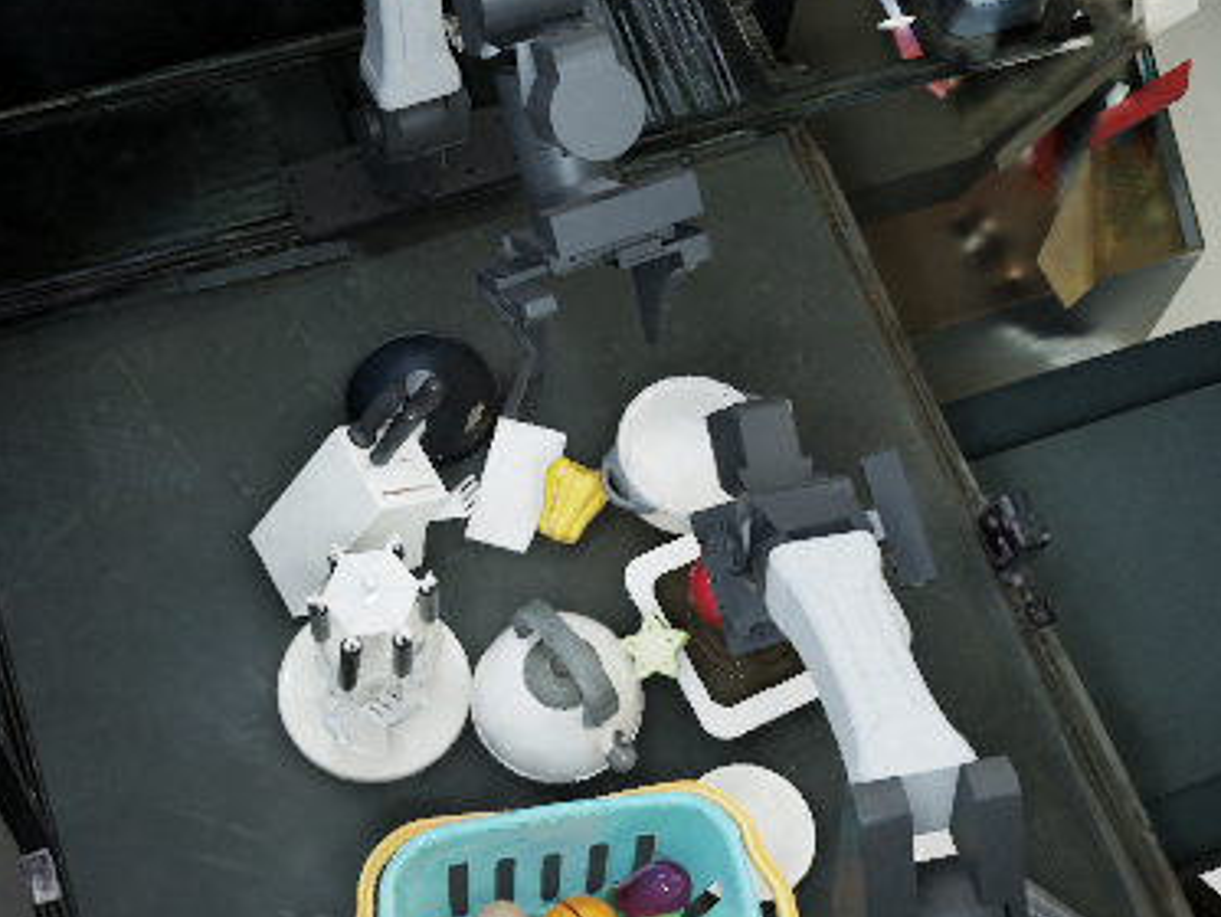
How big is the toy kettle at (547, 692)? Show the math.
Actual span ≈ 12.1 cm
Edge pixels: (472, 692), (641, 692)
Span in the image = 641 − 472 = 169 px
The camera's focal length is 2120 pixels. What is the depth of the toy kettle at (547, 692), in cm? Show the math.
Distance from the camera = focal length × actual span ÷ span in the image = 2120 × 12.1 ÷ 169 = 151.8 cm
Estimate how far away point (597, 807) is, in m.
1.383
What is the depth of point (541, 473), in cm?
163.4
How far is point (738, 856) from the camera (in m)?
1.380
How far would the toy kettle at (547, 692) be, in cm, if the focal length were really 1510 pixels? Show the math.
Distance from the camera = focal length × actual span ÷ span in the image = 1510 × 12.1 ÷ 169 = 108.1 cm
